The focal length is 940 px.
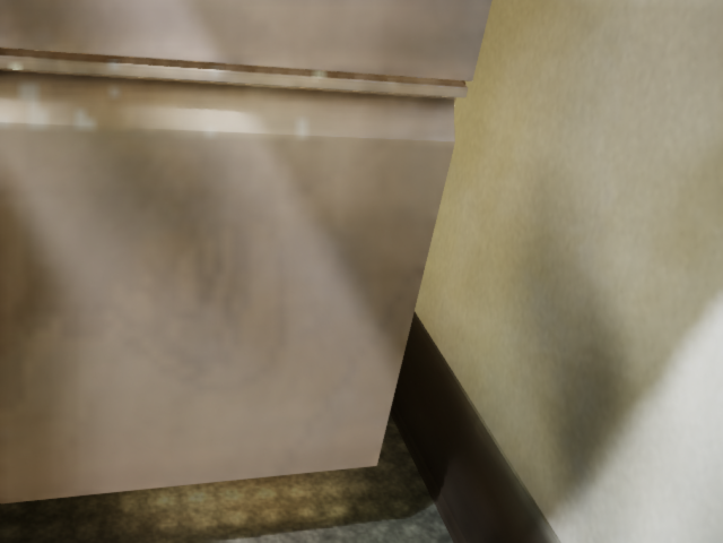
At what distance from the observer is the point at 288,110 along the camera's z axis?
0.519 m

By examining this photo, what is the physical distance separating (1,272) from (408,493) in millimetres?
406

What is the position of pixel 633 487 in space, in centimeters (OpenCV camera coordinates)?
(15.6, 12.4, 53.8)

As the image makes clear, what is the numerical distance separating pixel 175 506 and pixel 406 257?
286 millimetres

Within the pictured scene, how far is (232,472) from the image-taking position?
631 millimetres

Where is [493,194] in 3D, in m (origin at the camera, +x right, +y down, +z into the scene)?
(0.099, -0.058, 0.702)

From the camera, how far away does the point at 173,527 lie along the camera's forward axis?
69.9 cm

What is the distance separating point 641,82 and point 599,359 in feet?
0.545

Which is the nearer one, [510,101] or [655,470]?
[655,470]

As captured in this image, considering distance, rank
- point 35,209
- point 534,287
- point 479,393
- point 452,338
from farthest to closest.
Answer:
point 452,338 → point 479,393 → point 534,287 → point 35,209

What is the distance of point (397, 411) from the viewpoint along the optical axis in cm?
86.4

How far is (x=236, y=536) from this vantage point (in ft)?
2.305

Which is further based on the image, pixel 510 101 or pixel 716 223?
pixel 510 101

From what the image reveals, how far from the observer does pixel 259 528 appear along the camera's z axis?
28.10 inches

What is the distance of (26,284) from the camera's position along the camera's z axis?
20.10 inches

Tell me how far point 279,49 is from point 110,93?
91mm

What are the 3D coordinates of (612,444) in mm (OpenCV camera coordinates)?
(150, 103, 557)

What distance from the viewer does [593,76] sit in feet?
1.901

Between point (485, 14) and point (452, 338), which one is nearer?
point (485, 14)

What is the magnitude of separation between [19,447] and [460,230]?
37.1 cm

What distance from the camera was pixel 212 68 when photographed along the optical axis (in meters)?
0.487

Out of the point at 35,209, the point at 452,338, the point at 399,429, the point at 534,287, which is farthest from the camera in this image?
the point at 399,429

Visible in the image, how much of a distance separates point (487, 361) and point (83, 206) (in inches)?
13.28
